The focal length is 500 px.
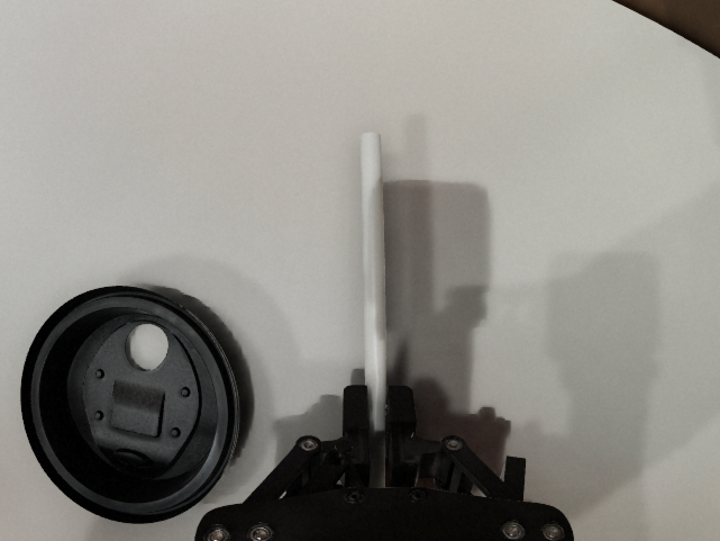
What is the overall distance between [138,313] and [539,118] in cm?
19.0

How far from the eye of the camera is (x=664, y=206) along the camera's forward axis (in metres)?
0.204

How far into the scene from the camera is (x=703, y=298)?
20.0 centimetres

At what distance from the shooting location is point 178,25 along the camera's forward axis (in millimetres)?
204

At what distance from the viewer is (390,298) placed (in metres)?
0.196

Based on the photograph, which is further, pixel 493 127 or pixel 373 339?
pixel 493 127

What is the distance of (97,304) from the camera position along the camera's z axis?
17.3cm

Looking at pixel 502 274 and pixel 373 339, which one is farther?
pixel 502 274

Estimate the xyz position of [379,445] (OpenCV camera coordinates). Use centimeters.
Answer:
(0.7, 6.1, 16.7)

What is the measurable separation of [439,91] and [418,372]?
0.387 ft

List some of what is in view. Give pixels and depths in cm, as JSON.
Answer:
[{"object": "black cup lid", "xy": [112, 420], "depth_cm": 17.9}, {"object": "white straw", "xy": [377, 269], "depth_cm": 17.2}]

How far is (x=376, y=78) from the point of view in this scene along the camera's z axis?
20.4 centimetres

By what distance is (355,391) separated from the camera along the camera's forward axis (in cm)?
16.3

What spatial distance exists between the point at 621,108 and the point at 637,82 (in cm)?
2.0

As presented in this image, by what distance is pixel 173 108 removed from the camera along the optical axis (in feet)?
0.656

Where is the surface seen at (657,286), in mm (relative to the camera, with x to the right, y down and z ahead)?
(135, 10, 200)
